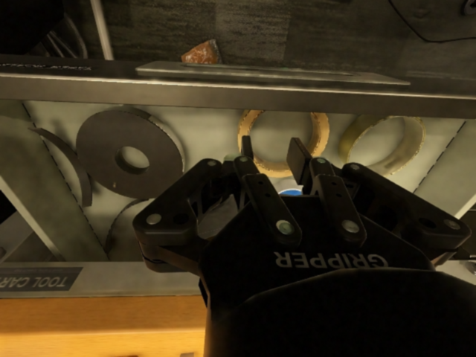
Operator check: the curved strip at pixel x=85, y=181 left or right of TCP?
left
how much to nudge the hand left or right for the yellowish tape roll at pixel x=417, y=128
right 0.175 metres
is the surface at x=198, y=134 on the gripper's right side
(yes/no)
no
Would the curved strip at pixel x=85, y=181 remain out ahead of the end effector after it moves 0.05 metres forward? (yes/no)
yes
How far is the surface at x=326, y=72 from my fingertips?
roughly 0.093 metres
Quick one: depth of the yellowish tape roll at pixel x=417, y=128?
roughly 0.219 metres
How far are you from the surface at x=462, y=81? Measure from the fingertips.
roughly 0.225 metres
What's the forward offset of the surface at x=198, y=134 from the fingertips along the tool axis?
roughly 0.073 metres
